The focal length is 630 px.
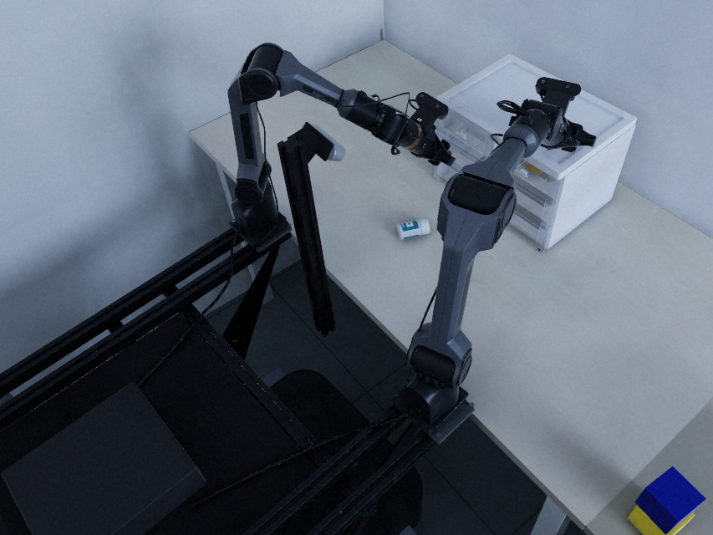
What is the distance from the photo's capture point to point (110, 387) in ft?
4.143

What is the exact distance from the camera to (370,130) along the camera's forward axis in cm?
120.4

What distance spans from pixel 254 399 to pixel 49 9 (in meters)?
0.951

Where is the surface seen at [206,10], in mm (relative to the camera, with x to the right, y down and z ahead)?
(-378, -646, 1586)

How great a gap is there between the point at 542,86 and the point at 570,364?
0.528 metres

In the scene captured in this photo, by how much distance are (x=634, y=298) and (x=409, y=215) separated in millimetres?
525

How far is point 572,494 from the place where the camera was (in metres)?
1.062

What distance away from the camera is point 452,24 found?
171.6 centimetres

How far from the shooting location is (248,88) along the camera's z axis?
1.137 meters

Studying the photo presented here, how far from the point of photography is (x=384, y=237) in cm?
146.4

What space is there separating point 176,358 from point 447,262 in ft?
2.149

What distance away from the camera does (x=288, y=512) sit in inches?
41.55

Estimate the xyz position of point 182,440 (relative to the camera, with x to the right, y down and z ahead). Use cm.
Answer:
(-32.4, 32.3, 117.8)

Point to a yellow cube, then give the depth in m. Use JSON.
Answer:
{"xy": [639, 519], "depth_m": 0.999}

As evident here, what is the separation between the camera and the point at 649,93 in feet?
4.374

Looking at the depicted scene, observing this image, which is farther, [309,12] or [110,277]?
[110,277]

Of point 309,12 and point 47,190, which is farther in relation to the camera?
point 309,12

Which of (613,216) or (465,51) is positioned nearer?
(613,216)
